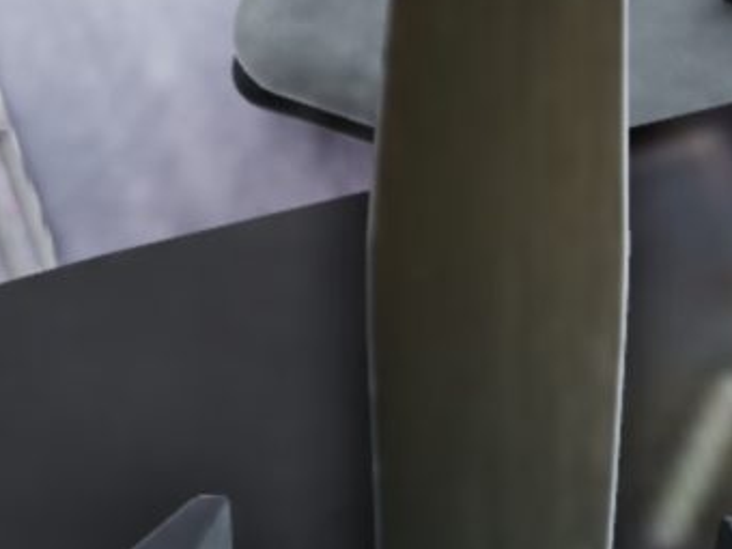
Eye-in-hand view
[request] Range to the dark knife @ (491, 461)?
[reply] Roughly 4.6 in.
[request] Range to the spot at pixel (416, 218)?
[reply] Roughly 4.7 in.
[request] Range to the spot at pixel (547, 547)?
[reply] Roughly 4.7 in.
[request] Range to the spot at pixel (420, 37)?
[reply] Roughly 4.8 in.
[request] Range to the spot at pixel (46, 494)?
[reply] Roughly 5.5 in.
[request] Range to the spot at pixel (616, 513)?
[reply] Roughly 5.3 in.
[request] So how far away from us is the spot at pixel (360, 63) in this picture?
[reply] Roughly 30.6 in.
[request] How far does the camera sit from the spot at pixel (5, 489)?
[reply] Roughly 5.5 in.
